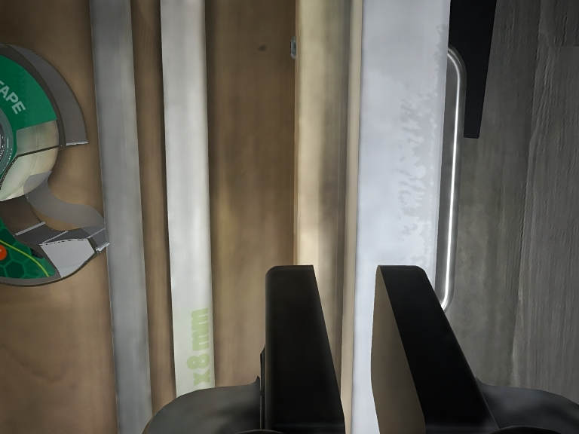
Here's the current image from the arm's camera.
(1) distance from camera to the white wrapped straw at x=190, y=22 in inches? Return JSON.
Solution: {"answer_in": 7.8}
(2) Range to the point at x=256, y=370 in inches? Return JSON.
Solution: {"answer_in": 9.2}
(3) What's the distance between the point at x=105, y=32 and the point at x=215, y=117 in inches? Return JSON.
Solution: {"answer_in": 2.0}
